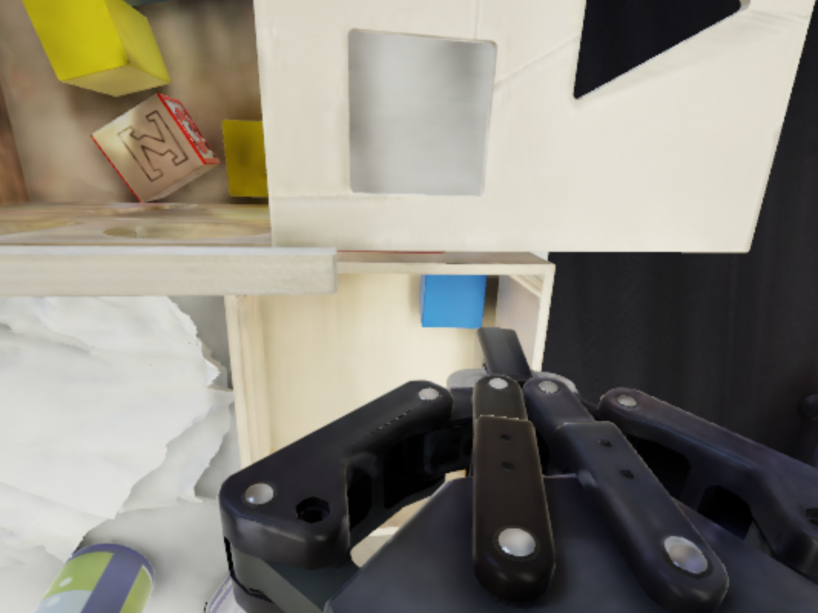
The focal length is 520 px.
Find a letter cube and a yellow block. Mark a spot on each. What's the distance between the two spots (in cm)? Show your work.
Letter cube: pixel (166, 148), depth ~ 19.8 cm
Yellow block: pixel (100, 60), depth ~ 17.0 cm
Gap across the image ~ 1.8 cm
Depth gap = 19.8 - 17.0 = 2.8 cm
Straight-line distance = sqrt(gap across the image**2 + depth gap**2) = sqrt(1.8**2 + 2.8**2) = 3.3 cm
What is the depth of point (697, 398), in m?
1.248
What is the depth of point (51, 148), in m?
0.218
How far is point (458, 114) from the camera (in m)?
0.243
